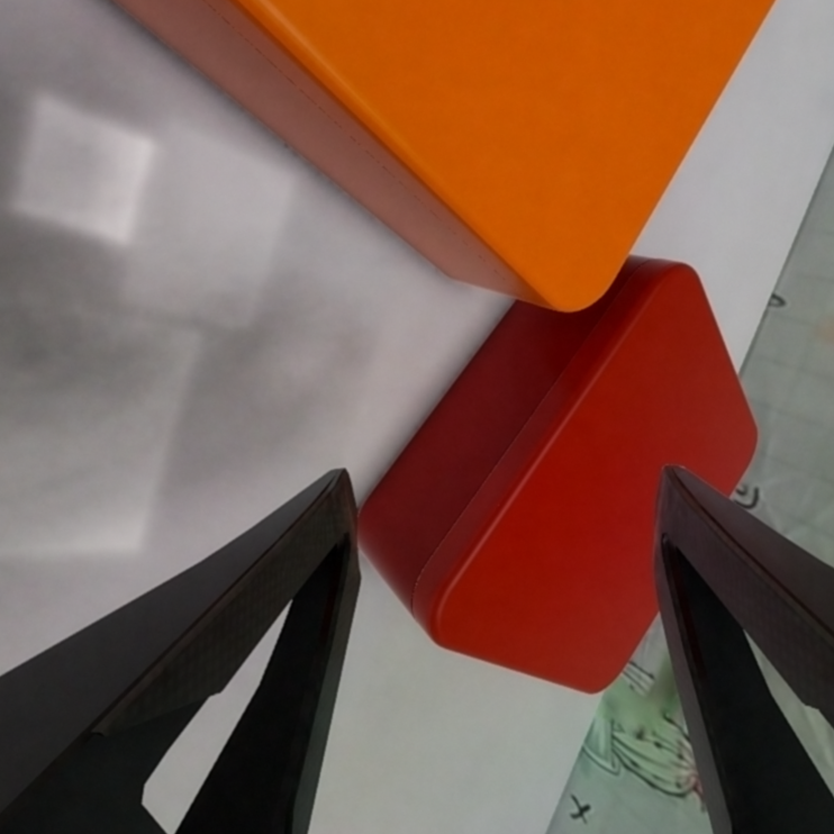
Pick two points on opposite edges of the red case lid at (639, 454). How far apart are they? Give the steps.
Real span ≈ 17.8 cm
Opposite edges: (491, 663), (723, 338)
Span in pixels = √((723 - 491)² + (663 - 338)²) = 399 px
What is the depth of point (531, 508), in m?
0.19
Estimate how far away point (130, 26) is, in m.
0.13
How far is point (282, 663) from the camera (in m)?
0.08
